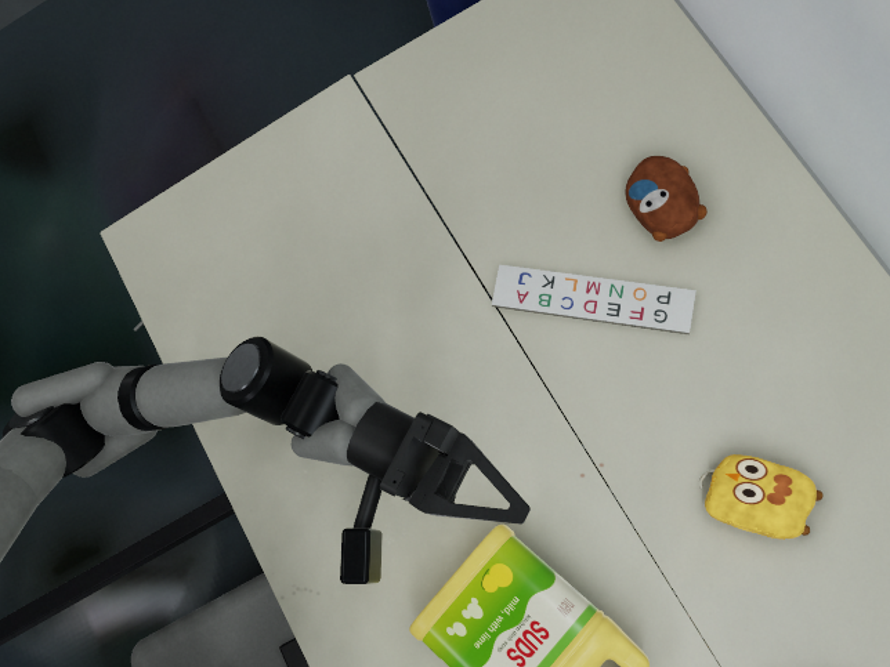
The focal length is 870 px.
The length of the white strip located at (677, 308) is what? 23.2 centimeters
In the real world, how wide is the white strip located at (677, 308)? 5.1 centimeters
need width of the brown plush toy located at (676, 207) 7.7 centimeters
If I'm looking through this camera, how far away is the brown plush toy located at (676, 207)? 98.0 centimeters
